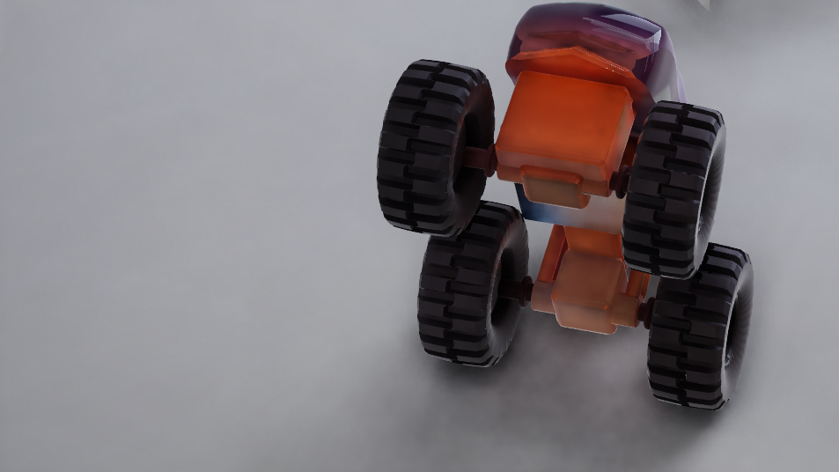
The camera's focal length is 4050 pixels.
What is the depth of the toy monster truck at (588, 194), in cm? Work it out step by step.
Actual size ≈ 5.5 cm
Endpoints: (377, 155), (714, 218)
Size in the image = sqrt((714 - 377)^2 + (218 - 155)^2) = 343 px
Depth = focal length * actual size / size in the image = 4050 * 5.5 / 343 = 64.9 cm
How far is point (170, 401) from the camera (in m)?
0.69
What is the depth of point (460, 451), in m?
0.67
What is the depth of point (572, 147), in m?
0.64
